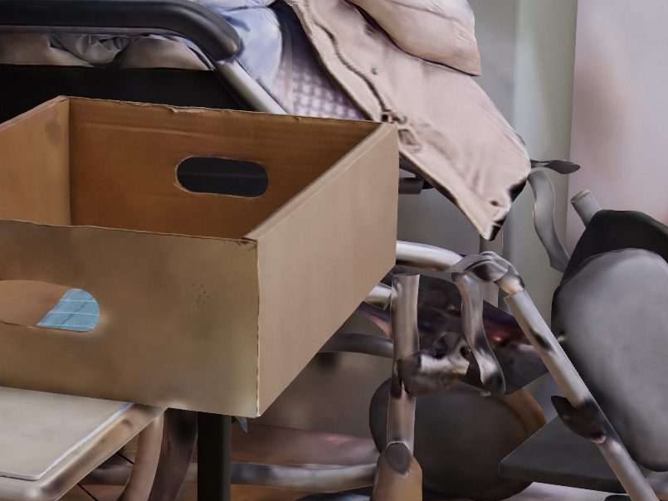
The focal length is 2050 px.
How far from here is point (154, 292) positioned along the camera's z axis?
3.965 feet

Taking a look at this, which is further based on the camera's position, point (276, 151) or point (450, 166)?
point (450, 166)

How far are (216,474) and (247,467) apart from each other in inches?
12.33

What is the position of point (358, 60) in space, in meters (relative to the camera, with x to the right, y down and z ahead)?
(0.023, -0.179, 1.931)

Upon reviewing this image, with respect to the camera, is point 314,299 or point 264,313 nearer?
point 264,313

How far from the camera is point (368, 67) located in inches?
76.21

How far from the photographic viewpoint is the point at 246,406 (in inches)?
47.76

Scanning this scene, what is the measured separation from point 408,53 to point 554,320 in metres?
0.299

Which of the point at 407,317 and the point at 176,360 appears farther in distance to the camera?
the point at 407,317

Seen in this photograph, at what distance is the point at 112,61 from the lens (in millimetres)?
1857

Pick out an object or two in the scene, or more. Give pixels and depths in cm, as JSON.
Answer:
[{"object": "wheelchair", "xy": [468, 372], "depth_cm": 188.2}, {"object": "brown cardboard box", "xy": [207, 261], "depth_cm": 119.6}]

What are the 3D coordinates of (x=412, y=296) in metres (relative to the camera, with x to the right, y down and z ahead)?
(0.069, 0.041, 1.829)

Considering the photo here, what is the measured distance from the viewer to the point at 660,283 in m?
1.874

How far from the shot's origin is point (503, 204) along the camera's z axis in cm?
199.6

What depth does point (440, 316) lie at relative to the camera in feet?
6.216

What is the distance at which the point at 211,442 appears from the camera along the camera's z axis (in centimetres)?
159.5

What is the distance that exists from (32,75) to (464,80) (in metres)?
0.439

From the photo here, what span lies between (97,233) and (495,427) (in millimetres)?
1131
